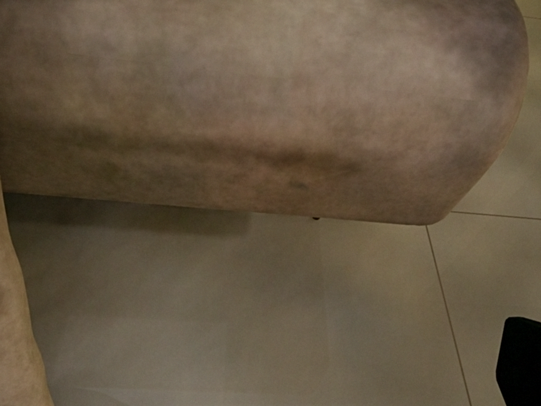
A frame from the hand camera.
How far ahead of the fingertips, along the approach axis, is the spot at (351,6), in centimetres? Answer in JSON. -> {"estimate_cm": 24.3}
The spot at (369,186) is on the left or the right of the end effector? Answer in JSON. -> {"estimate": "right"}
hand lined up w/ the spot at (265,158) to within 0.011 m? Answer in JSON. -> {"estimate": false}
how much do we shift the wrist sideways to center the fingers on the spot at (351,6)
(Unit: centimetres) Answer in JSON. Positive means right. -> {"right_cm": 5.6}
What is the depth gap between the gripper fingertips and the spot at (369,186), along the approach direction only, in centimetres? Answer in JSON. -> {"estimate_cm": 26.6}
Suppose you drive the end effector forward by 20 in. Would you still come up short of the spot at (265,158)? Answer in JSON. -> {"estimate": false}
